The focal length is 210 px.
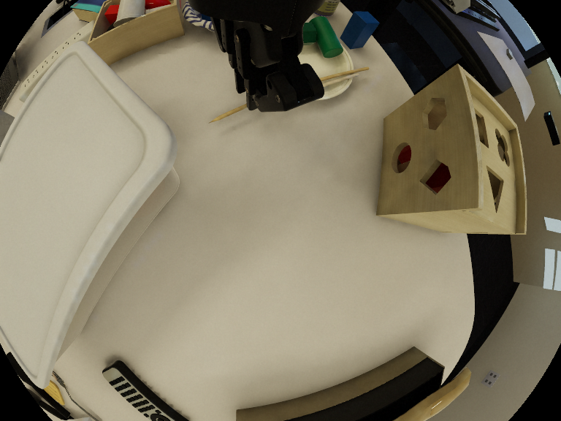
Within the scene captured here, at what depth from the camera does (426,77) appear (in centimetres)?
118.9

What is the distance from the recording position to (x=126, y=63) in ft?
0.655

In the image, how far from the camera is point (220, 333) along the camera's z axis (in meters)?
0.203

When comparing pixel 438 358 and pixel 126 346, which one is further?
pixel 438 358

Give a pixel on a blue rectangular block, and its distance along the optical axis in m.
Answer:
(358,34), 0.214 m

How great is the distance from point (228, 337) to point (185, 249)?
108mm

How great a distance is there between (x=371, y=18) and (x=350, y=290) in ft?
1.186

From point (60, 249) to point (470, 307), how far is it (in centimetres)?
55.7

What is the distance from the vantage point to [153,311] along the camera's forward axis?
0.193 metres

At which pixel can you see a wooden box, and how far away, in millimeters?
(448, 138), 132 millimeters

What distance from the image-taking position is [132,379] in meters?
0.166

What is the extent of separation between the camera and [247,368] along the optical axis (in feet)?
0.668

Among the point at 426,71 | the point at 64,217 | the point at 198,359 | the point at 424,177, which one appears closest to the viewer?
the point at 64,217

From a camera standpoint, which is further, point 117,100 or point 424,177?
point 424,177

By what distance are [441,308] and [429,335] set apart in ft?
0.161

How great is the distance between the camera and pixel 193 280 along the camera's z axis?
20.3cm

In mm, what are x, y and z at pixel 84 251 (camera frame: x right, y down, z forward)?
(-117, 24, 88)

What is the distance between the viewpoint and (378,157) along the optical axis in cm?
24.1

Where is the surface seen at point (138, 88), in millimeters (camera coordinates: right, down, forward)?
(-184, -159, 202)

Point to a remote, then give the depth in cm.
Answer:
(163, 412), 16.2 cm
